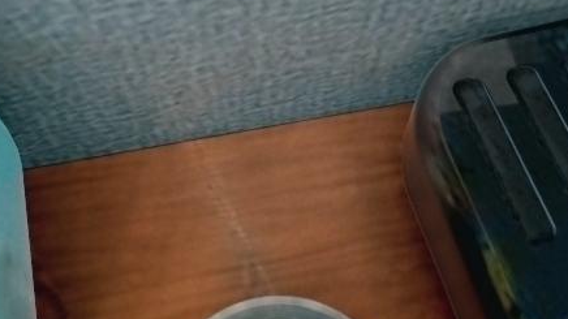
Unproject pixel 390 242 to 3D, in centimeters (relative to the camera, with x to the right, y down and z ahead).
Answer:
(4.5, 3.5, 27.5)

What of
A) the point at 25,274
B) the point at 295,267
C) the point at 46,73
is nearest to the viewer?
the point at 25,274

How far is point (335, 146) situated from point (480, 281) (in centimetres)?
9.4

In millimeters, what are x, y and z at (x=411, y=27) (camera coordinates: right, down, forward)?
(54, -56, 275)

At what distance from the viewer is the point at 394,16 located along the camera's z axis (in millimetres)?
265

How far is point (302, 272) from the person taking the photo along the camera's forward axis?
0.883 feet

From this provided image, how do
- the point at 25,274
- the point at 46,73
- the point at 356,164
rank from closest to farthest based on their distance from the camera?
the point at 25,274
the point at 46,73
the point at 356,164

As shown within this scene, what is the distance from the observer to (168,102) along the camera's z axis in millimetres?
284

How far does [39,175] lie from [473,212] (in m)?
0.183

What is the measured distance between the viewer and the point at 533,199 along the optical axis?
9.29 inches

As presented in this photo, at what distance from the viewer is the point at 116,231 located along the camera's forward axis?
27.7cm

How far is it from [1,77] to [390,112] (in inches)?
6.53

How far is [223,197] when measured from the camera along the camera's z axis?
11.19 inches

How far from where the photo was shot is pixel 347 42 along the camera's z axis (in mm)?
274

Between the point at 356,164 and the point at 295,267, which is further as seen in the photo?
the point at 356,164

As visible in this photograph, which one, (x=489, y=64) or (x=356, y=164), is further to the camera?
(x=356, y=164)

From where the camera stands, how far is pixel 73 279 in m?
0.267

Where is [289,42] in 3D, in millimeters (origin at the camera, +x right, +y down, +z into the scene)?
(2, -48, 265)

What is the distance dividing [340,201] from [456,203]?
0.059m

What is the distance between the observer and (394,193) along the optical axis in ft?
0.938

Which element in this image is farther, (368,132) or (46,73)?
(368,132)

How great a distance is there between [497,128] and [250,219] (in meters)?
0.107

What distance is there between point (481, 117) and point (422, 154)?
0.087 feet
